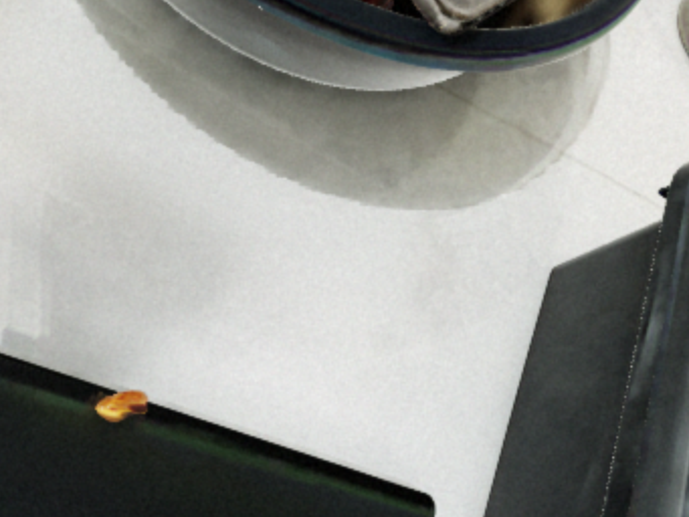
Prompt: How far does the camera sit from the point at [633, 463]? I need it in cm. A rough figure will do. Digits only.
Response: 23

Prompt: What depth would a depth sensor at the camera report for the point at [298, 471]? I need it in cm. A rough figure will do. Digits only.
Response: 22

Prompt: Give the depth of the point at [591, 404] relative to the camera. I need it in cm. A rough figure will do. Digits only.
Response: 29

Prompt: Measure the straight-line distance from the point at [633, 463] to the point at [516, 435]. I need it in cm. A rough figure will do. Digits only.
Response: 12

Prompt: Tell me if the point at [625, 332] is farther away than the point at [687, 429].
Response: Yes.

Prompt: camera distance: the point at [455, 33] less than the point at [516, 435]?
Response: Yes.

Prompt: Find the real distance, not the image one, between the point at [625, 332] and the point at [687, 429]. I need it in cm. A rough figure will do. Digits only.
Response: 8

